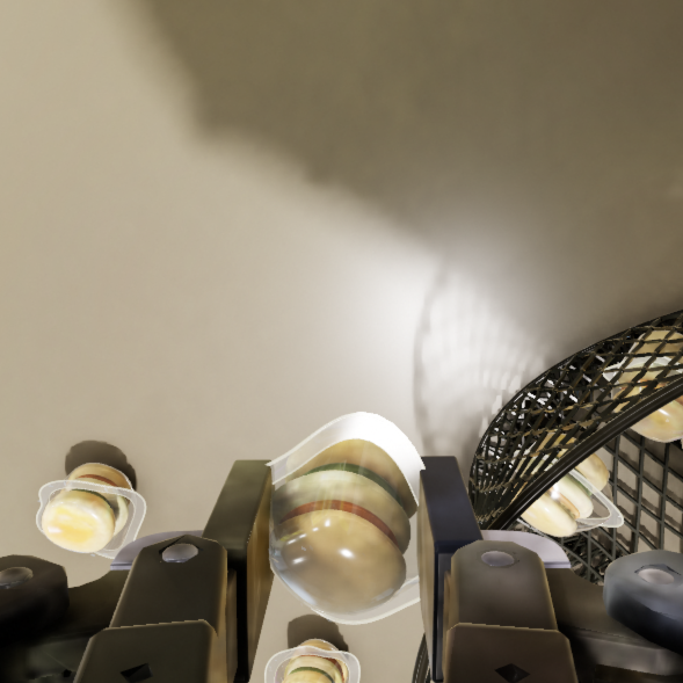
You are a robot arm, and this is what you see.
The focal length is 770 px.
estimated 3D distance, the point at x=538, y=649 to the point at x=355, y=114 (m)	0.193
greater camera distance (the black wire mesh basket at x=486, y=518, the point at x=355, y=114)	point at x=355, y=114
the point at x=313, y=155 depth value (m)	0.244
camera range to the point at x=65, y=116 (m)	0.249
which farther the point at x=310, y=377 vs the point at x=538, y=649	point at x=310, y=377
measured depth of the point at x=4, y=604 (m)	0.088
